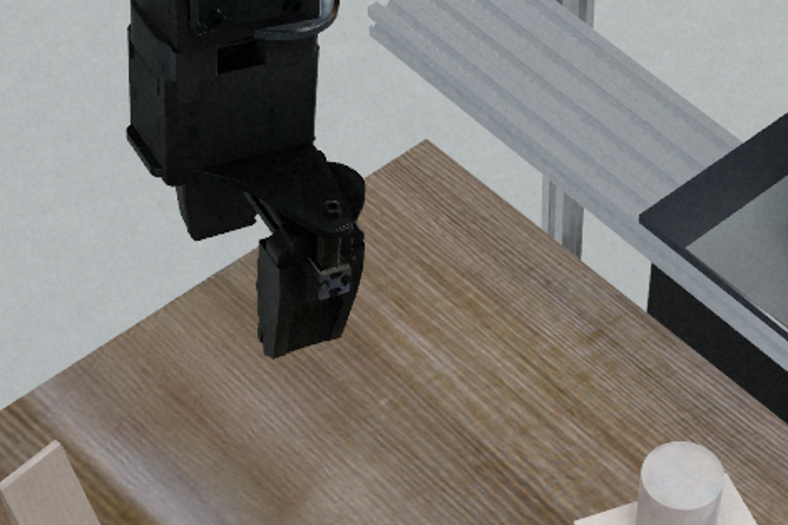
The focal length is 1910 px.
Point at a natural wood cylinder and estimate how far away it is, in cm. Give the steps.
Position in the image: (683, 490)
Endpoints: (639, 494), (721, 504)
Size in the image = sqrt((721 - 639)**2 + (504 - 494)**2) = 83 px
Physical size ~ 2.8 cm
Depth = focal length * physical size / size in the image = 1910 * 2.8 / 83 = 64.4 cm
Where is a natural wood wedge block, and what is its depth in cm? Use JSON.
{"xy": [52, 514], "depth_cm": 72.4}
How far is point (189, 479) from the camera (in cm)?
81.6
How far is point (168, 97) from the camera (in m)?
0.529
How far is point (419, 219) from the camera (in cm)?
90.6
